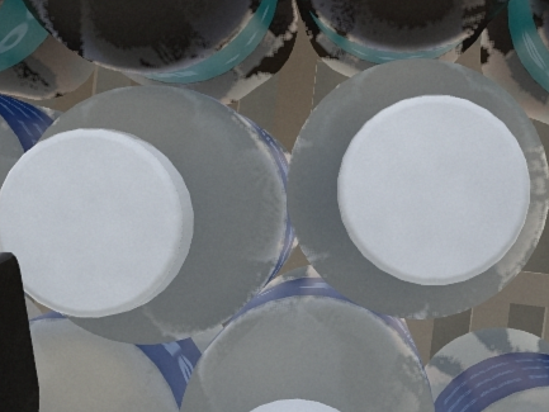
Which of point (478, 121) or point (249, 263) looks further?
point (249, 263)

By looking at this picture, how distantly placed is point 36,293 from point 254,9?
0.264 ft

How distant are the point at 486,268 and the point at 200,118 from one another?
0.210 ft

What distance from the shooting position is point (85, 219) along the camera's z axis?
168mm

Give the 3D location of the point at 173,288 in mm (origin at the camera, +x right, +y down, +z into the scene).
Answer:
(-18, 14, 187)

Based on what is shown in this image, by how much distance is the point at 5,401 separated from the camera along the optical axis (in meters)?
0.075

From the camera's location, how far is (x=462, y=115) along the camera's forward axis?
16.3 centimetres

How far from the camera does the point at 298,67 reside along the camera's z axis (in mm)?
329

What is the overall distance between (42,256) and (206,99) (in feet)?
0.195

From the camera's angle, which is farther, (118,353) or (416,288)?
(118,353)

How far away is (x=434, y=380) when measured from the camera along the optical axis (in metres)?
0.293

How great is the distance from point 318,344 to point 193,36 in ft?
0.207

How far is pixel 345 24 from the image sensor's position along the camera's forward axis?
208mm

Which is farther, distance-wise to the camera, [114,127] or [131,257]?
[114,127]

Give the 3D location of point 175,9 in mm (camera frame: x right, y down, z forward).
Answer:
(-18, -35, 196)

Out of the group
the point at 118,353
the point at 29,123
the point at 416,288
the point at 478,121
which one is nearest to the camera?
the point at 478,121

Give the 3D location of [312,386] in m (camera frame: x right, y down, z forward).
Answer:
(0.007, 0.031, 0.186)

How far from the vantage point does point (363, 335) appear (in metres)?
0.205

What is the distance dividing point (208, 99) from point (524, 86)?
0.090 metres

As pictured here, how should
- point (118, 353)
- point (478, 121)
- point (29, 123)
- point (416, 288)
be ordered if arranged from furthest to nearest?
point (29, 123) > point (118, 353) > point (416, 288) > point (478, 121)

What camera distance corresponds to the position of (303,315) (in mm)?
208

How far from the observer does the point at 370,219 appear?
0.165 m
